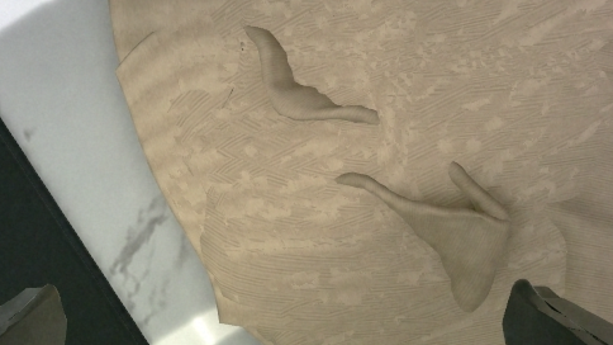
distance camera the surface at (260, 291) 11.3 in.
Work out how far the surface at (279, 299) is from the camera's viewpoint. 11.3 in.
So how far away from us is the surface at (115, 214) in this picture? 11.4 in.
Compute the norm of the vector from the surface at (115, 214) to the surface at (108, 179). 0.5 in.
Give me the depth of the surface at (108, 179). 11.3 in.
What's the depth of the surface at (337, 254) in this frame? 11.2 in.
What's the camera's distance to the surface at (63, 173)? 11.3 in.
